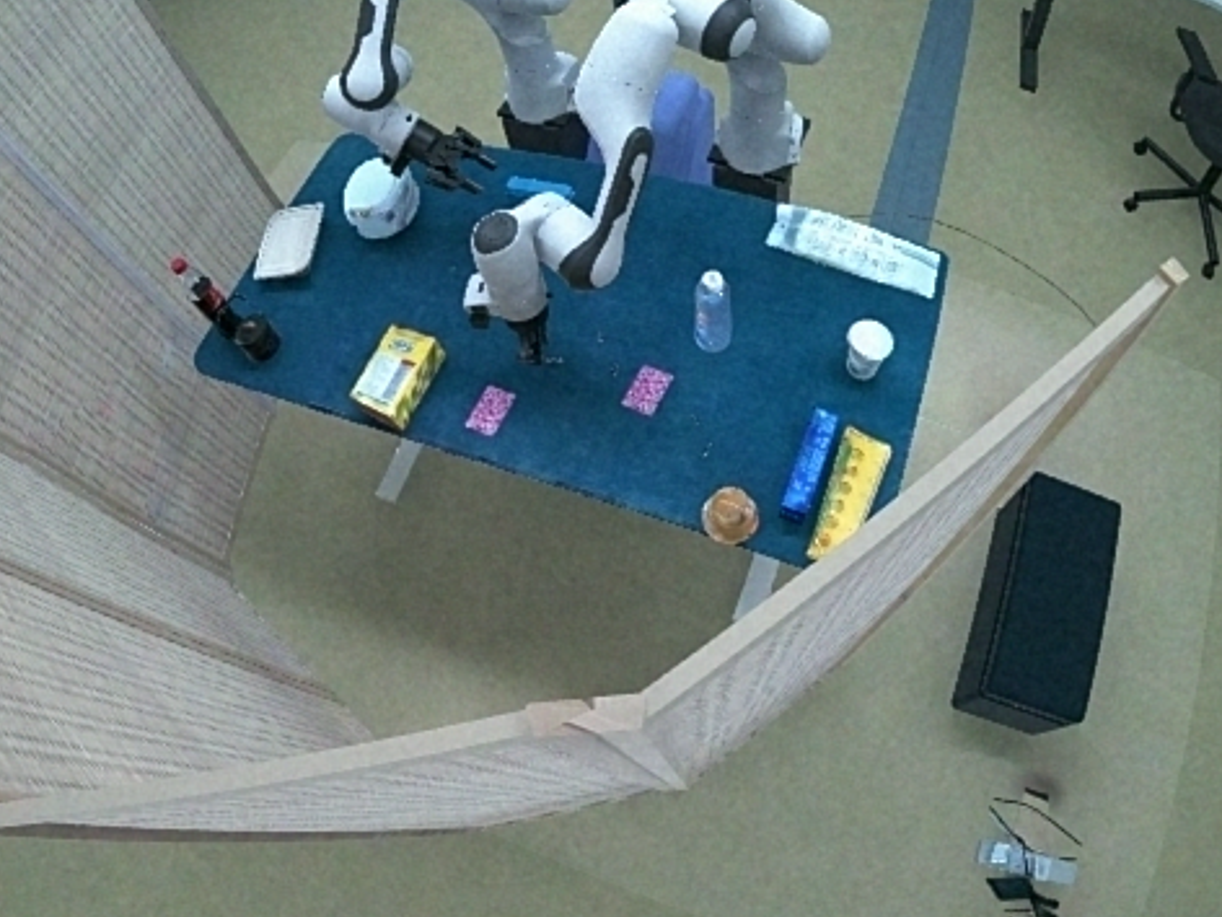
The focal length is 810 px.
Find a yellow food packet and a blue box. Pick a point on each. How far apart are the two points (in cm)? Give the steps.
Yellow food packet: at (381, 382), depth ≈ 139.0 cm
Blue box: at (816, 428), depth ≈ 124.4 cm
Difference in the image plane ≈ 73.3 cm
Depth difference = 139.0 - 124.4 = 14.6 cm
Straight-line distance = √(difference in the image plane² + depth difference²) = √(73.3² + 14.6²) = 74.7 cm
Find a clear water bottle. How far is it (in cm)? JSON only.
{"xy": [718, 304], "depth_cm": 123.8}
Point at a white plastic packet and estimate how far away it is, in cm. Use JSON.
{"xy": [886, 262], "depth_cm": 136.6}
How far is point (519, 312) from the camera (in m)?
1.206
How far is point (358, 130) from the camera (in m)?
1.293
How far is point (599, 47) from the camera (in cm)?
94.2
